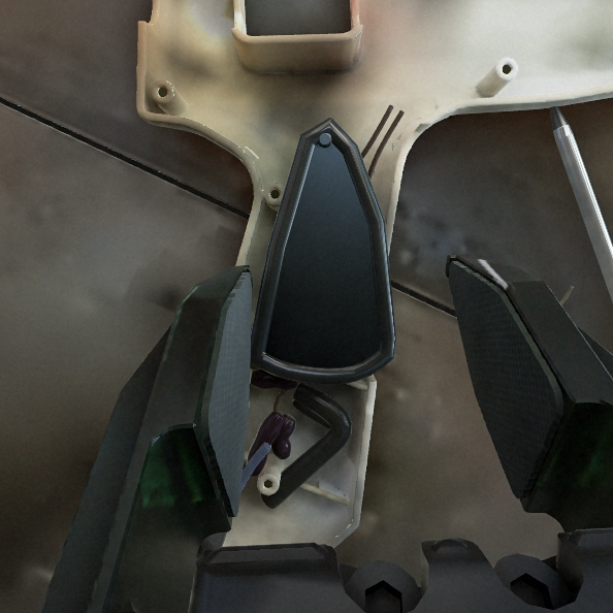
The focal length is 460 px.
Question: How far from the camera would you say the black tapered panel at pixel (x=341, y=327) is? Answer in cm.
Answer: 10.9 cm

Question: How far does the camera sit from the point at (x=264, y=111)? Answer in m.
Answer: 0.121 m

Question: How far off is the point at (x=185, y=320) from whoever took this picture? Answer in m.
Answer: 0.075 m

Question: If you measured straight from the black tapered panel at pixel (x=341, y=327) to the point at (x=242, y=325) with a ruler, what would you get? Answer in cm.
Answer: 2.7 cm

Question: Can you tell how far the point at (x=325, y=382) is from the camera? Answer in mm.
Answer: 110 mm

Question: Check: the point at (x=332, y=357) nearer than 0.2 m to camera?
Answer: yes

